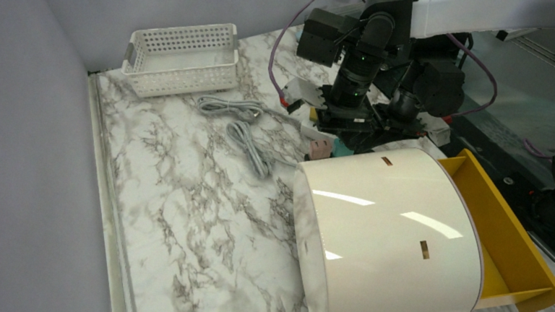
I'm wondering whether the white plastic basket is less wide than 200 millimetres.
nope
